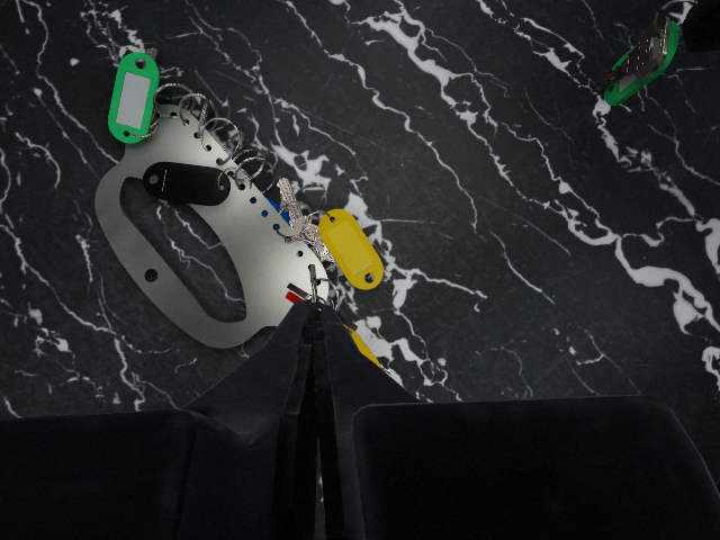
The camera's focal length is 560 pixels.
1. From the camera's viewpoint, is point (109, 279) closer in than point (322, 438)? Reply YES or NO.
NO
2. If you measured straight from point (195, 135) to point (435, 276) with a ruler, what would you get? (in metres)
0.160m
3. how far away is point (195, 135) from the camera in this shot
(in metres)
0.321m
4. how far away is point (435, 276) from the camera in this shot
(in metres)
0.314m
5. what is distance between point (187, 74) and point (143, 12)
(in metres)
0.047m
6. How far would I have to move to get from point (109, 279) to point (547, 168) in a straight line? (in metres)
0.257m
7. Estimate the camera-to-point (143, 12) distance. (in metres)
0.330m
